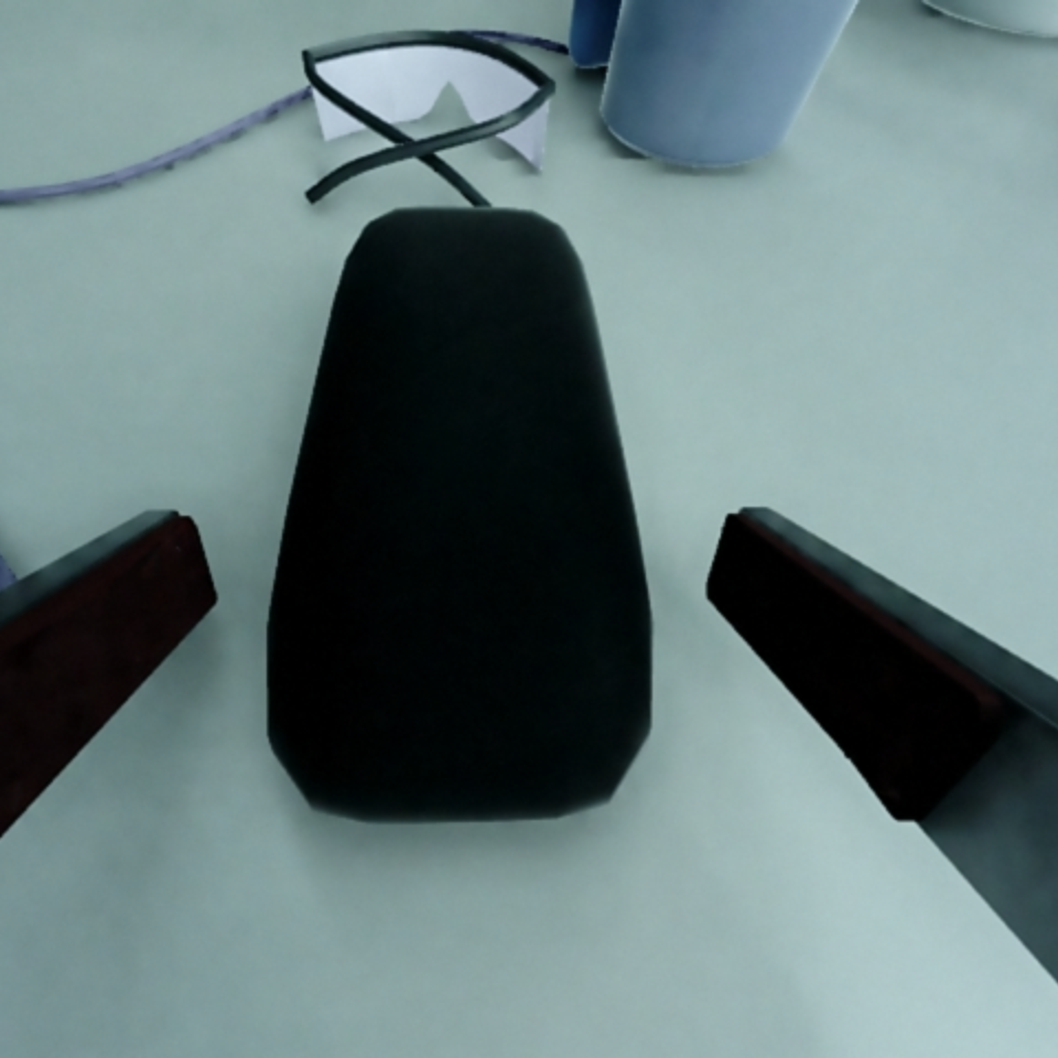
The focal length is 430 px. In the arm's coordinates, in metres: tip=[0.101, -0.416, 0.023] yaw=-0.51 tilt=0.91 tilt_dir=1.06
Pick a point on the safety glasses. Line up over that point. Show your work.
Safety glasses: pixel (353, 91)
Going straight down, the gripper lands at: (466, 585)
Offset right in the picture ≈ -0.043 m
Offset up in the picture ≈ 0.189 m
Picture right, in the arm's axes = (cos(yaw), sin(yaw)) = (cos(-0.51), sin(-0.51)) = (0.873, -0.488)
Picture up, in the arm's axes = (-sin(yaw), cos(yaw)) = (0.488, 0.873)
Move = offset right × picture right + offset up × picture up = -0.043 × (0.873, -0.488) + 0.189 × (0.488, 0.873) = (0.055, 0.186) m
Target = tip + move = (0.101, -0.416) + (0.055, 0.186) = (0.156, -0.230) m
Length of the move = √(0.055² + 0.186²) = 0.194 m
Lined up before moving (within 0.02 m)? 0.194 ≥ 0.02, so no
